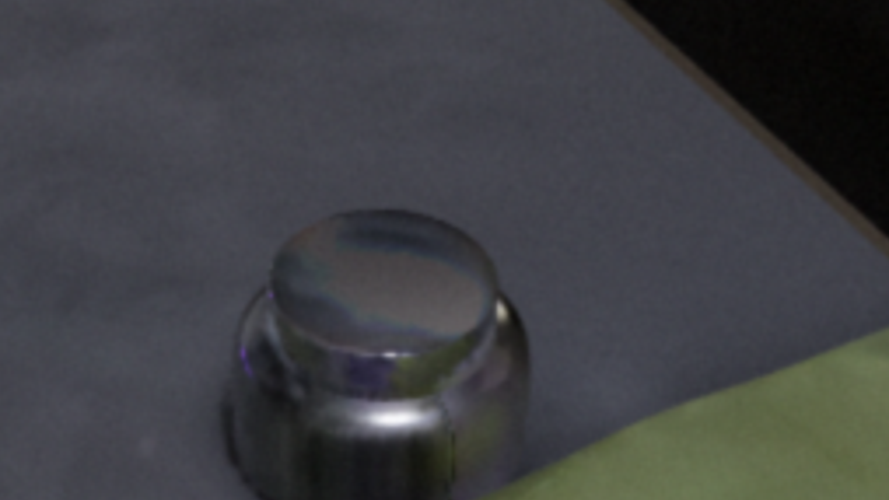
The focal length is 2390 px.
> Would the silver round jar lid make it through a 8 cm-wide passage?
Yes
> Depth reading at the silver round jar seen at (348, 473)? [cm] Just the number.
62.8
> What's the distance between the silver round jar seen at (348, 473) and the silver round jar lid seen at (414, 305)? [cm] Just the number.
4.7
